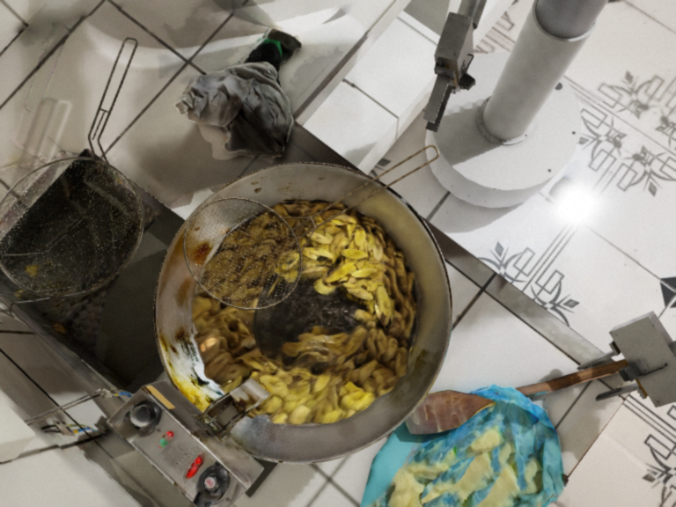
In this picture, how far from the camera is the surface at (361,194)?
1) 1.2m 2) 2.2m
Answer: 1
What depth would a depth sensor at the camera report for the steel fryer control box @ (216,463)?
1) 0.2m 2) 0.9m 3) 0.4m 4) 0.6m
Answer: 2
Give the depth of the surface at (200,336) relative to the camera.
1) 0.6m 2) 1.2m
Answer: 2
